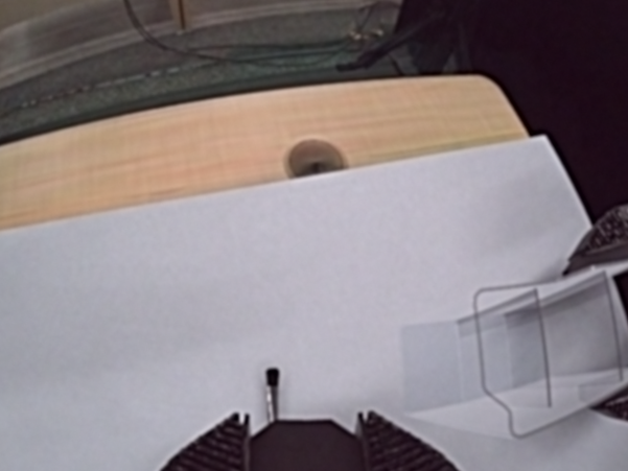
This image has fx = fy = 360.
> How far left/right must the TCP travel to sit in line with the surface at (262, 137)?
(A) left: 2.7 centimetres
(B) right: 2.7 centimetres
A
> what sideways move puts the gripper in line with the surface at (5, 149)?
(A) right: 27.1 centimetres
(B) left: 27.1 centimetres
B
> Tell me which way, left or right, the TCP should go for the surface at (128, 131).
(A) right
(B) left
B
> Robot, how far forward along the tool axis is the surface at (128, 131) from your fingertips?
(A) 39.0 centimetres
(B) 20.4 centimetres
B
> How far is the surface at (5, 149) beyond where the jaws currently end, along the gripper axis?
(A) 86.1 centimetres
(B) 188.8 centimetres
(C) 17.9 centimetres
(D) 39.3 centimetres
C
